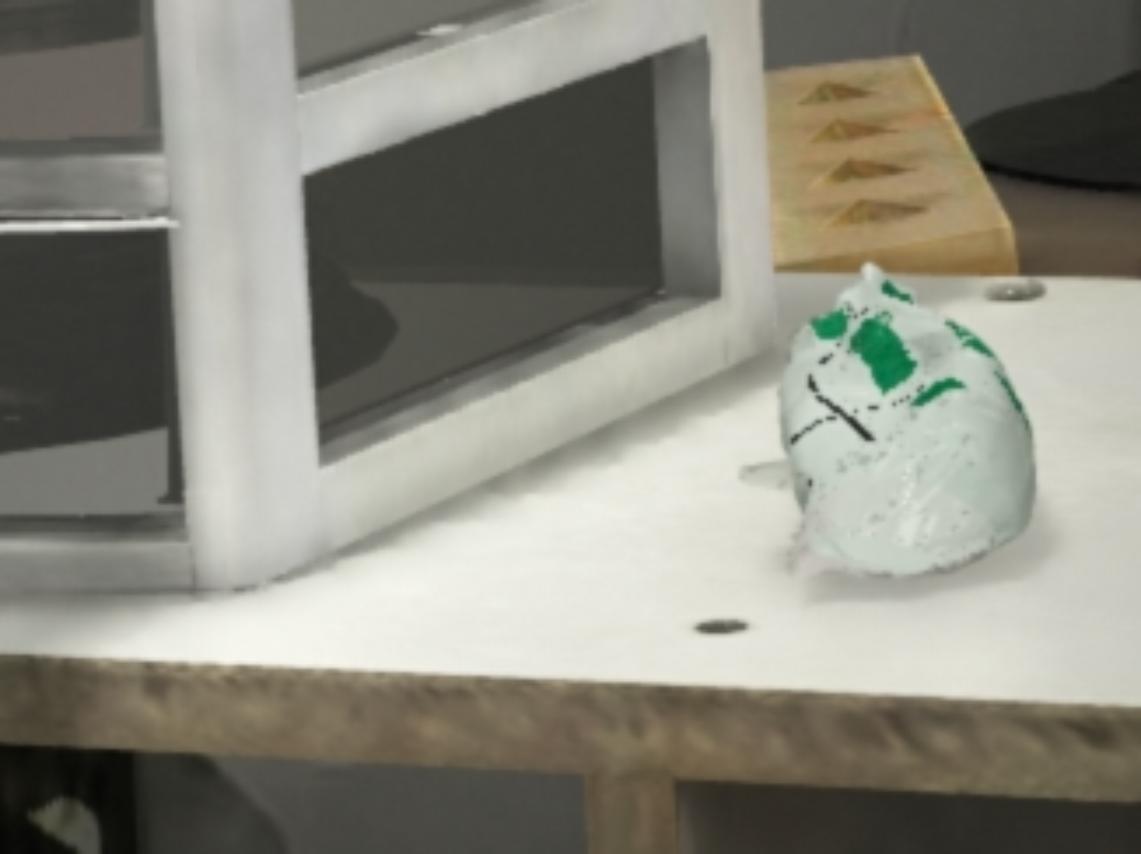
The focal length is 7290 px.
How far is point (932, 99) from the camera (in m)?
1.60
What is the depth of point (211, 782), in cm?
226.3
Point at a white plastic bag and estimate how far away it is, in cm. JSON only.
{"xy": [946, 428], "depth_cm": 99.5}
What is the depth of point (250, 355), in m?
1.01
